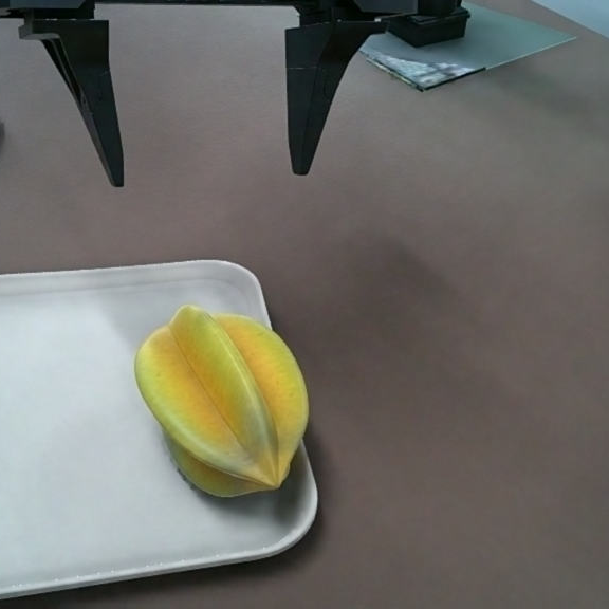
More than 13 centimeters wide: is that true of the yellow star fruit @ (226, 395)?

No.

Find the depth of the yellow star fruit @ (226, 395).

39.6 centimeters.

